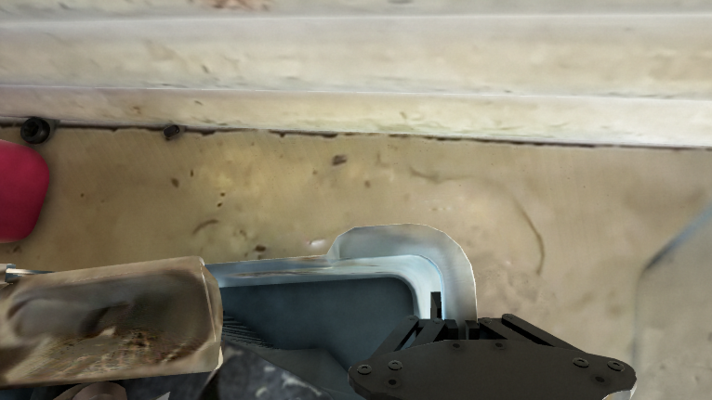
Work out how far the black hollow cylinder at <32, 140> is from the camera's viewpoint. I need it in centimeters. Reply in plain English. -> Seen from the camera, the black hollow cylinder at <32, 140> lies at a depth of 35.5 cm.
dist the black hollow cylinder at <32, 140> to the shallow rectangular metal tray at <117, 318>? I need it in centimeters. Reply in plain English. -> Going straight from the black hollow cylinder at <32, 140> to the shallow rectangular metal tray at <117, 318> covers 25.7 cm.
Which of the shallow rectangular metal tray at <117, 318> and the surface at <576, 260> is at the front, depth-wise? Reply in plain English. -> Comparing how far the shallow rectangular metal tray at <117, 318> and the surface at <576, 260> are from the camera, the nearer is the shallow rectangular metal tray at <117, 318>.
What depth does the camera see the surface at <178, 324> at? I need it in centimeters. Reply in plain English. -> The surface at <178, 324> lies at roughly 19.1 cm from the camera.
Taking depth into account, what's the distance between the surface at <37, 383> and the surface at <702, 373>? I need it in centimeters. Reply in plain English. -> The direct distance between the surface at <37, 383> and the surface at <702, 373> works out to 37.7 cm.
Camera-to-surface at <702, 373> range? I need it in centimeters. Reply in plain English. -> The surface at <702, 373> lies at roughly 25.2 cm from the camera.
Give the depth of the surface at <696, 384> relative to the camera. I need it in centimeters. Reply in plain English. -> The surface at <696, 384> sits 25.2 cm from the camera.
